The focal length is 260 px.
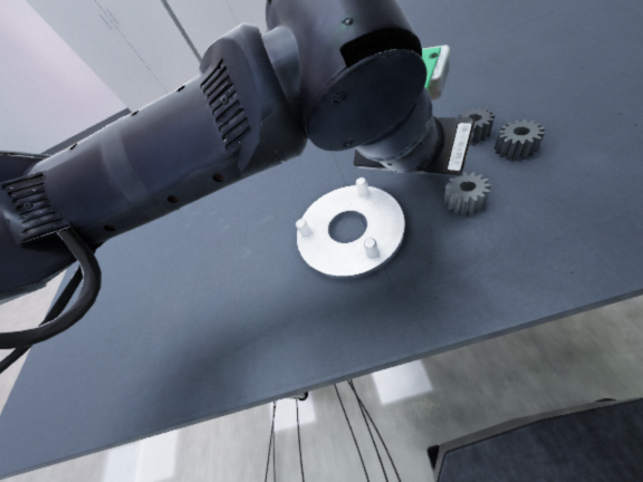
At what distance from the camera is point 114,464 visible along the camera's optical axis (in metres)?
1.139

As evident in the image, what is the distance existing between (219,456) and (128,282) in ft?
3.387

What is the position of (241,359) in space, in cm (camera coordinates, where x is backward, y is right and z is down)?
(-28.1, -9.0, 13.2)

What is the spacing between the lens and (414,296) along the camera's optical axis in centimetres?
26.3

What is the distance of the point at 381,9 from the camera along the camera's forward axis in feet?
0.325

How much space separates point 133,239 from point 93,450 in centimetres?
32.1

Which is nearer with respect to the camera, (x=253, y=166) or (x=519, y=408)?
(x=253, y=166)

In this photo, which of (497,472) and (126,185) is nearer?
(126,185)

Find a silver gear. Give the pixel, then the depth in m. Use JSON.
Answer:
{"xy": [477, 189], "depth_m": 0.279}

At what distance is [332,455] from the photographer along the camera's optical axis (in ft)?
3.061

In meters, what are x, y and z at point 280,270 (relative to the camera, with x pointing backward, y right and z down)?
(-0.330, -0.054, 0.038)

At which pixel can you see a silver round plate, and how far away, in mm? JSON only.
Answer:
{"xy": [349, 261], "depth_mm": 297}

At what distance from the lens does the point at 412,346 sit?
240 millimetres

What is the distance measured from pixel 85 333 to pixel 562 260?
1.991ft

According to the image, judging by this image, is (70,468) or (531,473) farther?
(70,468)

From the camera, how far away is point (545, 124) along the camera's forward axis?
328mm

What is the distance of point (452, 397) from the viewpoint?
0.924 meters

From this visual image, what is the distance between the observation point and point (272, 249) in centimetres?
35.3

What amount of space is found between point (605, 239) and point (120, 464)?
179.1 centimetres
